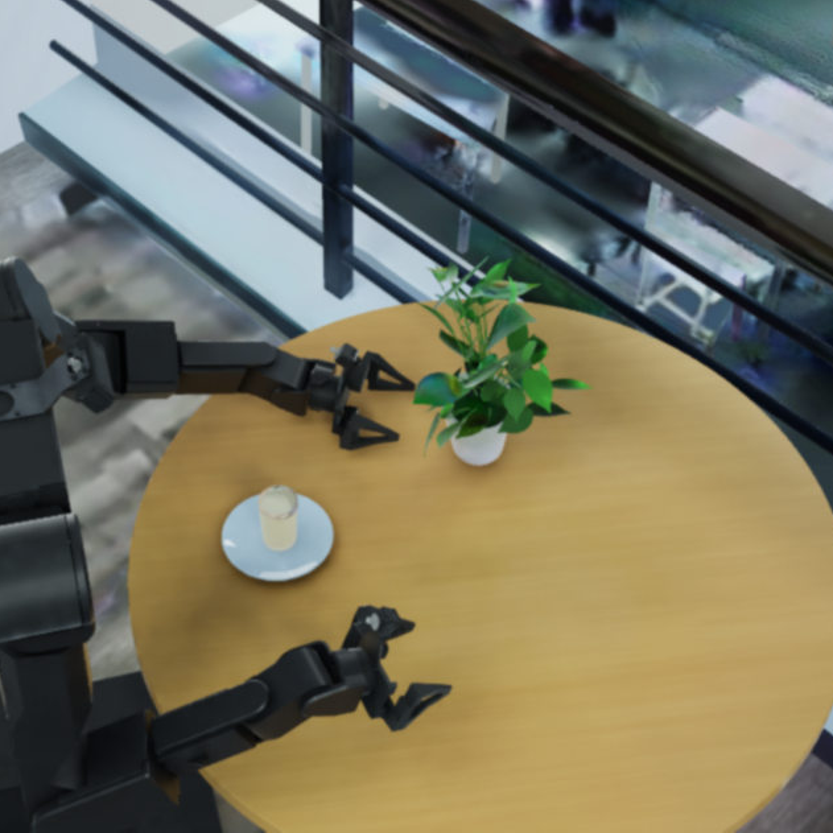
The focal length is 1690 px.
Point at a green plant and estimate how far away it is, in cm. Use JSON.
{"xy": [485, 401], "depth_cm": 244.5}
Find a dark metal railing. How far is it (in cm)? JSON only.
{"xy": [829, 236], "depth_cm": 257.6}
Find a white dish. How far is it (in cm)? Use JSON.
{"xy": [242, 549], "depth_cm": 238.9}
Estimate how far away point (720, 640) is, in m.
2.328
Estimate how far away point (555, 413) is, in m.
2.443
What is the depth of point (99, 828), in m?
1.987
